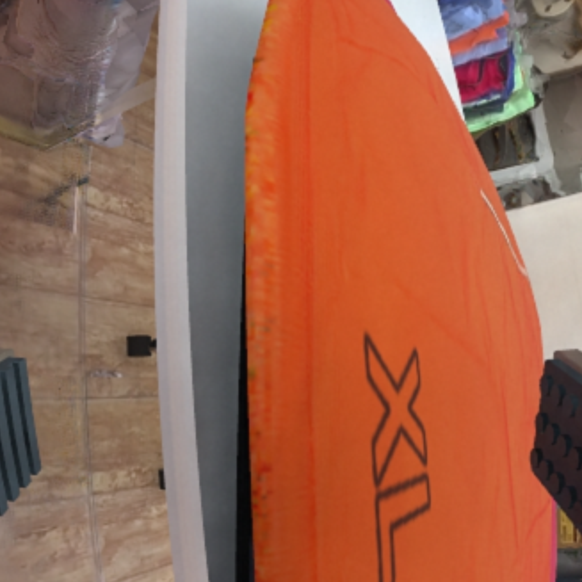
Distance of the orange shorts at 412,476 from the lens? Tell me briefly.
Looks like 14.2 centimetres.
How far into the scene is pixel 257,531, counting from the camera? Tell me briefly.
Close to 9.0 centimetres.
Estimate how far from the lens pixel 278,511 is. Tell me briefly.
9.2 centimetres.
I need the actual distance from pixel 565,442 to the orange shorts at 412,476, not the on-screen one. Tell me briefly.
Close to 7.8 centimetres.
the camera and pixel 315,20 more than 8 centimetres apart?
Yes.
Roughly how far is pixel 438,98 from pixel 278,511 in the actual scene? Tell me briefly.
approx 20.8 centimetres
Of pixel 565,442 and pixel 410,413, which lies nearer to the camera? Tell me briefly.
Pixel 565,442 is closer to the camera.
Pixel 438,98 is how far from the camera? Tell me briefly.
Depth: 24.3 centimetres.
